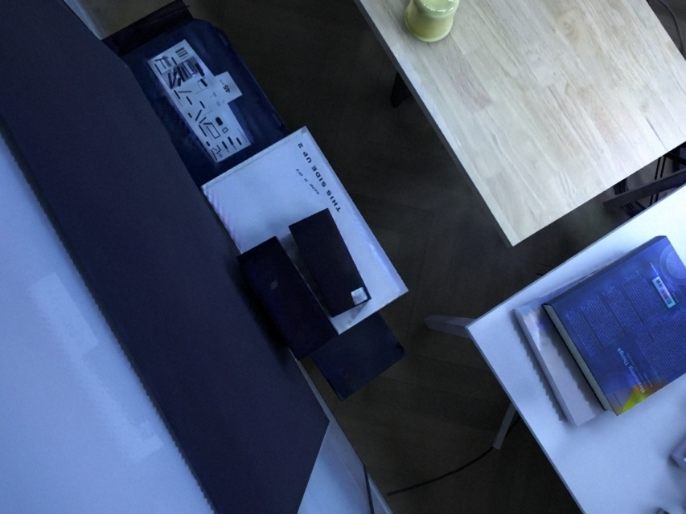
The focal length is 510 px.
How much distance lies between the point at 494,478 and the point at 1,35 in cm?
161.9

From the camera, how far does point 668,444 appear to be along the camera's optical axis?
90.2cm

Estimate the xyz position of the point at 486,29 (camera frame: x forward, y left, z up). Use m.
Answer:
(1.009, -0.285, 0.453)

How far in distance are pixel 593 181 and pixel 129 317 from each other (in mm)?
871

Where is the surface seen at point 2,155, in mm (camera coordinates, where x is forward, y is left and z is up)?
(487, 313, 94)

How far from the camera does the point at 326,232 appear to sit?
1.03 m

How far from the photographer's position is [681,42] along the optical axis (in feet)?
5.66

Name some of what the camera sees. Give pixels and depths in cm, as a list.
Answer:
- black box (327, 244): 102.4 cm
- dark blue book (607, 315): 84.7 cm
- white book (550, 349): 88.5 cm

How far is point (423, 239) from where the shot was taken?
165.7cm

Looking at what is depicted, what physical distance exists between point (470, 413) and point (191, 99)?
1.21 meters

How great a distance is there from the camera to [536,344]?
88.6 cm

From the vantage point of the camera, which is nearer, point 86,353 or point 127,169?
point 86,353

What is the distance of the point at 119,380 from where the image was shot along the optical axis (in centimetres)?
44.2

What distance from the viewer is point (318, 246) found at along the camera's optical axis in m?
1.02

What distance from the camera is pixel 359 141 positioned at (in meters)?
1.69

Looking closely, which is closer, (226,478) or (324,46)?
(226,478)

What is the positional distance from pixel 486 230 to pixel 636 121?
0.70 meters

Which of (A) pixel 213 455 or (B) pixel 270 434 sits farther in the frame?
(B) pixel 270 434
